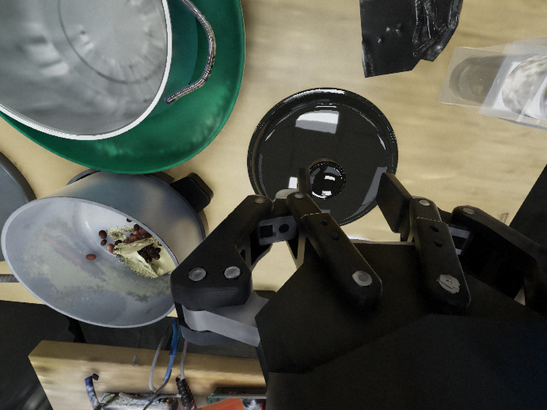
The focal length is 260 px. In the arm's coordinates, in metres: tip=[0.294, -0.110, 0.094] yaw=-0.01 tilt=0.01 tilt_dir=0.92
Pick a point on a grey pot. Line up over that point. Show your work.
Grey pot: pixel (163, 202)
Spot straight below the gripper: (340, 175)
Error right in the image ≈ -0.130 m
Error up in the image ≈ -0.029 m
Image right, in the arm's axes = (cos(yaw), sin(yaw)) = (cos(-0.01), sin(-0.01)) = (1.000, -0.010)
Image up, in the arm's axes = (-sin(yaw), cos(yaw)) = (0.010, 1.000)
Move = error right · image right + error up · image up = -0.130 · (1.000, -0.010) + (-0.029) · (0.010, 1.000) = (-0.130, -0.028) m
Target = tip + move = (0.294, -0.110) + (-0.130, -0.028) = (0.164, -0.138) m
Length of the move = √((-0.130)² + (-0.028)²) = 0.133 m
Already lined up (within 0.02 m)? 0.133 ≥ 0.02, so no
